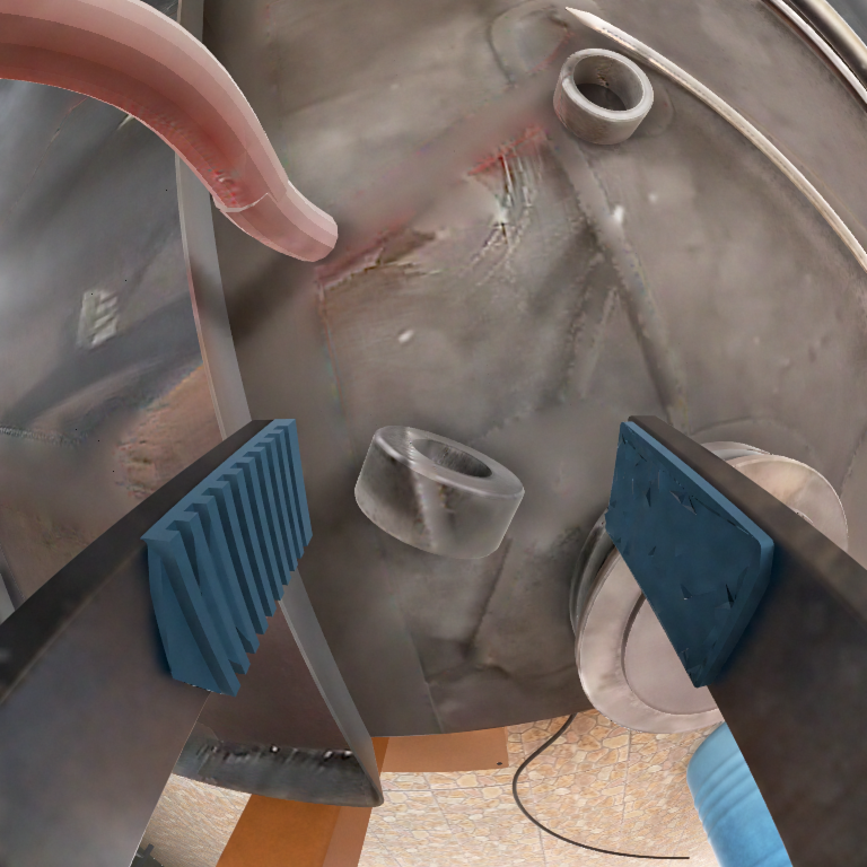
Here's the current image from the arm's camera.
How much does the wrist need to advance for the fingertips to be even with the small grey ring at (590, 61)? 5.9 centimeters.
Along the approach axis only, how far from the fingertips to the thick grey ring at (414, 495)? 1.5 centimeters.
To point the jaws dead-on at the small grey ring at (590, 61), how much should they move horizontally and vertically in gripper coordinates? Right: 4.5 centimeters, then up: 11.5 centimeters.
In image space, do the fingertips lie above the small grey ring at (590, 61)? No.
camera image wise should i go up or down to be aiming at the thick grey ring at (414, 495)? Down.
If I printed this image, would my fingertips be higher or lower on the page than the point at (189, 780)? Higher.
